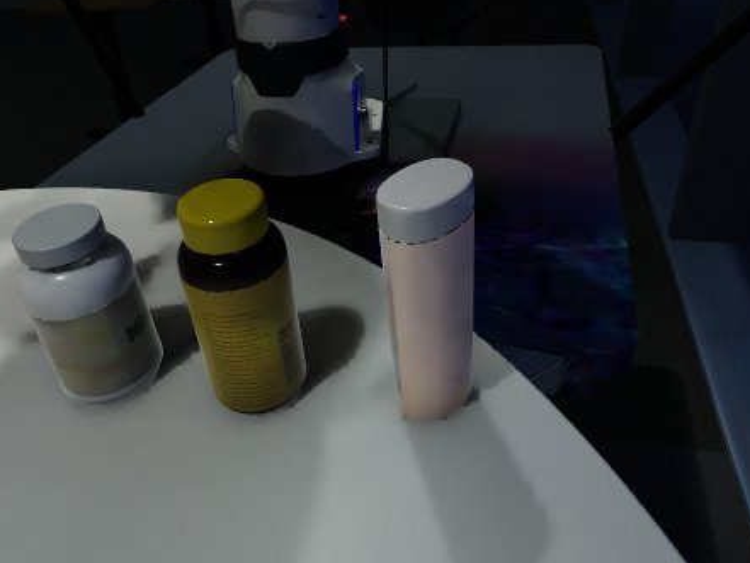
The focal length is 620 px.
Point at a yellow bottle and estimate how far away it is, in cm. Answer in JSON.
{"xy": [257, 363], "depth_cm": 28.5}
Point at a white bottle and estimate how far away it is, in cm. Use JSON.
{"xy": [92, 318], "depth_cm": 29.4}
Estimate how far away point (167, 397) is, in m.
0.324
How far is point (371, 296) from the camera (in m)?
0.373
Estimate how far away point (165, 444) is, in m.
0.298
